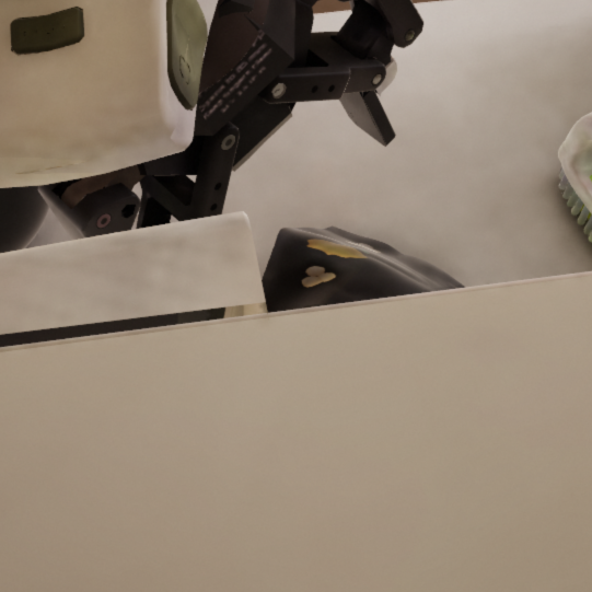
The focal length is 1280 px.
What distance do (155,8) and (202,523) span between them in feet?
0.473

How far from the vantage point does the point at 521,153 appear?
0.712 metres

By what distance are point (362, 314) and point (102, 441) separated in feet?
0.193

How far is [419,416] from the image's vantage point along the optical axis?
9.76 inches

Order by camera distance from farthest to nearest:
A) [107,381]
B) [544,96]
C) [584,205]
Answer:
[544,96]
[584,205]
[107,381]

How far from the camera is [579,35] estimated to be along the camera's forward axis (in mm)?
771

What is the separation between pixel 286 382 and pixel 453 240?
433mm

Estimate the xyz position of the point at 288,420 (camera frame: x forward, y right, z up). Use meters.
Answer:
(0.246, -0.001, -0.024)

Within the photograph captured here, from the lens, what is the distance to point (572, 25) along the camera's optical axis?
30.57 inches

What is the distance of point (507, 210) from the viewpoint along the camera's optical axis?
687mm

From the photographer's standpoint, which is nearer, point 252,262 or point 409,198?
point 252,262

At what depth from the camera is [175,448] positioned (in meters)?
0.242

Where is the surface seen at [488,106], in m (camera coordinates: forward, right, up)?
(0.733, 0.110, 0.108)

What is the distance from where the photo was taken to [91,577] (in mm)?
226

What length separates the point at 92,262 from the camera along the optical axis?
0.267 meters

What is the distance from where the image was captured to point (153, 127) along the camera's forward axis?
1.042ft

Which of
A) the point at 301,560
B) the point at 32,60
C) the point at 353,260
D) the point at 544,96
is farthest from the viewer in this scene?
the point at 544,96

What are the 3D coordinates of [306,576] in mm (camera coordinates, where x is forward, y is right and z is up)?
(227, 2, -49)

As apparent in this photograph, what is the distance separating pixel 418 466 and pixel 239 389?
0.124 ft

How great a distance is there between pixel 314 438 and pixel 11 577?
61 mm

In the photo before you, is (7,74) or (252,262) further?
(7,74)
